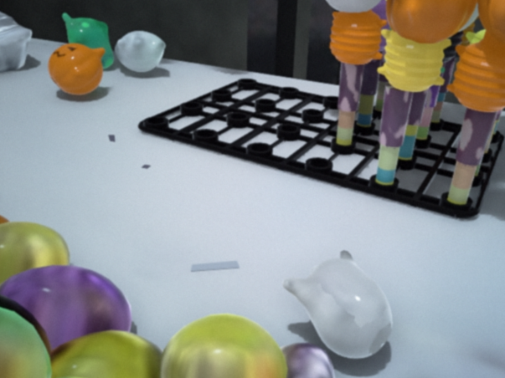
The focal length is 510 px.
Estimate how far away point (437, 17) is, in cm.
19.9
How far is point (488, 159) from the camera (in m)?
0.300
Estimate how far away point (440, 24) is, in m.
0.202
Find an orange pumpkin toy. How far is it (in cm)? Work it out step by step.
Pixel: (74, 73)
Edges: (72, 94), (78, 43)
Apparent size = sqrt((78 - 72)^2 + (94 - 43)^2) = 51 px
Physical size ≈ 3.4 cm
Distance = focal length * physical size / apparent size = 510 * 3.4 / 51 = 34.0 cm
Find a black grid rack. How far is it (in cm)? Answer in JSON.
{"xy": [359, 184], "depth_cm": 25.8}
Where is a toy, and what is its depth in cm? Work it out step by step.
Pixel: (350, 36)
Edges: (345, 145), (360, 12)
Apparent size = sqrt((360 - 345)^2 + (145 - 12)^2) = 134 px
Physical size ≈ 7.4 cm
Distance = focal length * physical size / apparent size = 510 * 7.4 / 134 = 28.2 cm
